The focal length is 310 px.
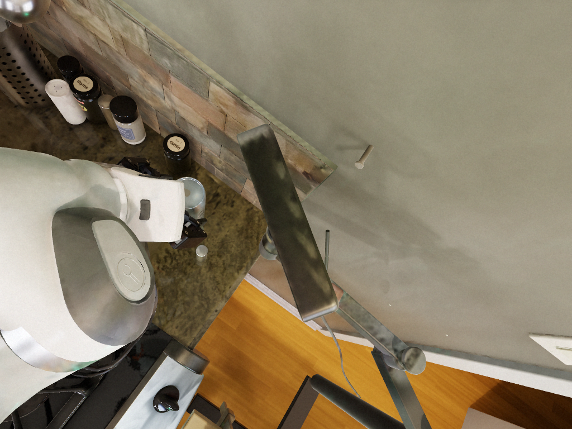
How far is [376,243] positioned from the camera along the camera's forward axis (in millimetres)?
529

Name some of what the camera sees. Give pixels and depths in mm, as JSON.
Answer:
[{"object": "dark jar", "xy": [175, 165], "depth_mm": 613}, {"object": "white cylindrical shaker", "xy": [72, 115], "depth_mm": 602}, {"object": "black spice jar", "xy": [85, 88], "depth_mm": 560}, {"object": "stovetop grate", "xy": [81, 389], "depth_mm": 476}, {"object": "stove knob", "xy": [161, 405], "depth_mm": 551}]

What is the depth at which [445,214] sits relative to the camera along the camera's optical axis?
0.373 metres

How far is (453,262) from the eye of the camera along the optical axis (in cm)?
44.4

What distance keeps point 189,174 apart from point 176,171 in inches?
1.20

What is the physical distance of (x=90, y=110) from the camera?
599mm

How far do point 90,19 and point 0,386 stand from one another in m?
0.481

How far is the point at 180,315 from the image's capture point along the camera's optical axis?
58.9cm

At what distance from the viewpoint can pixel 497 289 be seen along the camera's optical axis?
1.429 feet

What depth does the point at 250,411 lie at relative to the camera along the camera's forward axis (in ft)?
4.565

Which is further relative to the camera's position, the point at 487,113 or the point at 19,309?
the point at 487,113

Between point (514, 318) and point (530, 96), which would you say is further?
point (514, 318)

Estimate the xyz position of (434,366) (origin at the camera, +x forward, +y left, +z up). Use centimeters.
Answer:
(167.7, -79.4, -80.9)

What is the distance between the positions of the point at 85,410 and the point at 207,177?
1.504 feet

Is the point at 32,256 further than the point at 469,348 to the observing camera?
No

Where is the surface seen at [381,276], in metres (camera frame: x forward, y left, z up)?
(0.627, -0.190, -0.123)

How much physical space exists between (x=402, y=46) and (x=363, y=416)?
505 mm

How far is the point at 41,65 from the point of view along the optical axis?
22.03 inches
